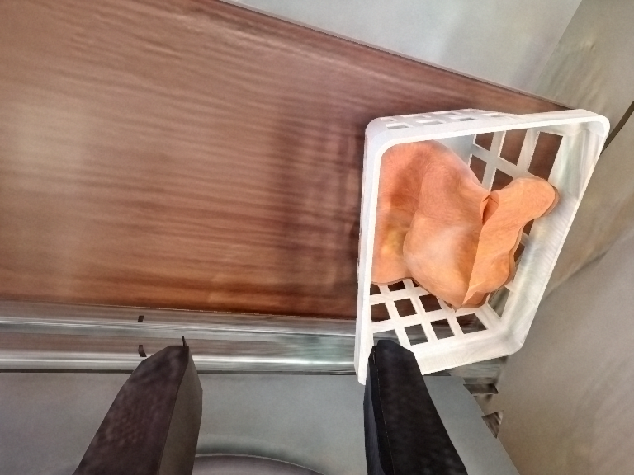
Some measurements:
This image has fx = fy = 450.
[INFO] the white basket at pixel (549, 242) / the surface at (312, 385) distance: 15.2 centimeters
[INFO] the surface at (288, 406) vs the surface at (169, 72) nearer: The surface at (169, 72)
[INFO] 3D dist the surface at (214, 124) to the surface at (288, 406): 15.5 centimeters
[INFO] depth reading for the surface at (215, 193): 23.4 centimeters
[INFO] the white basket at pixel (549, 242) depth from viewpoint: 22.6 centimeters
